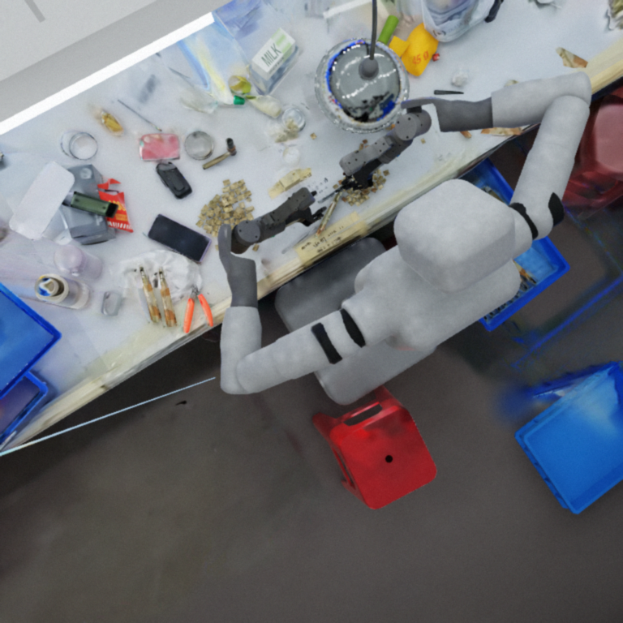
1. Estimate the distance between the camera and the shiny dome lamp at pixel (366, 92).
approximately 1.31 m
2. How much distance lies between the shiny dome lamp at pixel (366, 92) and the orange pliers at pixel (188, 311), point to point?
approximately 0.74 m
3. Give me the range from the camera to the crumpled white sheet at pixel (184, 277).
approximately 1.45 m
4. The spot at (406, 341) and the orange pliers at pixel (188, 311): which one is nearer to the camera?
the spot at (406, 341)
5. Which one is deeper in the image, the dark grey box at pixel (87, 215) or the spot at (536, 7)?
the spot at (536, 7)
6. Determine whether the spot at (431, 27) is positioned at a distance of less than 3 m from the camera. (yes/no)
yes
